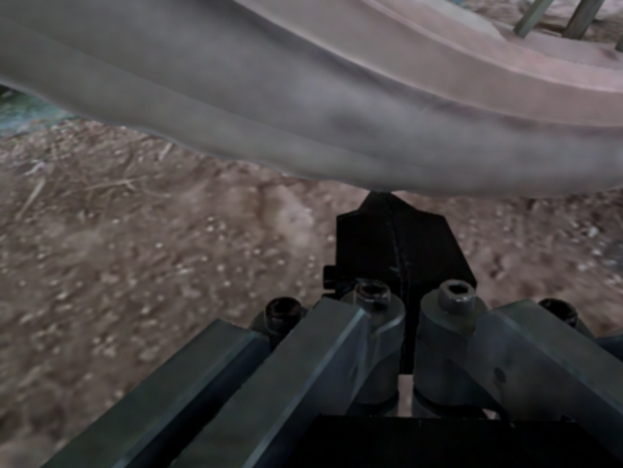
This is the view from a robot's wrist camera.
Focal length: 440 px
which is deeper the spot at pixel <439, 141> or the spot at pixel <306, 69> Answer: the spot at pixel <439, 141>
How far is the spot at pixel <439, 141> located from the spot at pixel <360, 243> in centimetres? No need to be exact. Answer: roughly 3 cm
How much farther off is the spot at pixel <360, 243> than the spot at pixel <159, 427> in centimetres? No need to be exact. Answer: roughly 4 cm
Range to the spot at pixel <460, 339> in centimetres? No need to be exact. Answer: roughly 6 cm
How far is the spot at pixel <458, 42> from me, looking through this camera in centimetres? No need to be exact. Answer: roughly 9 cm
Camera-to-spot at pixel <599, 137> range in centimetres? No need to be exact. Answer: roughly 12 cm
